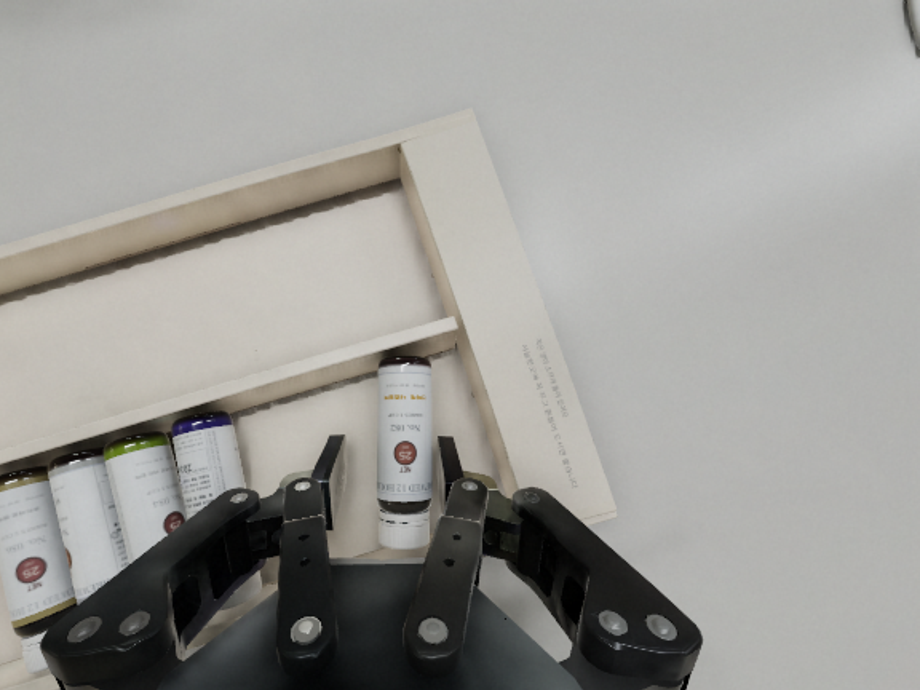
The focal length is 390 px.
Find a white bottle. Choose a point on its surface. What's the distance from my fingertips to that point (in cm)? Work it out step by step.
Where the fingertips would meet: pixel (392, 454), depth ≈ 17.8 cm
White bottle: pixel (414, 468), depth ≈ 15.8 cm
Ahead = object depth - fingertip depth = 15.8 - 17.8 = -2.0 cm
Right of the fingertips ≈ 1.0 cm
Down from the fingertips ≈ 0.3 cm
Straight-line distance = √(ahead² + right² + down²) = √((-2.0)² + 1.0² + 0.3²) = 2.3 cm
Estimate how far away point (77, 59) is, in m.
0.21
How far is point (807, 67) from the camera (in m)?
0.20
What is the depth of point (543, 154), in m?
0.20
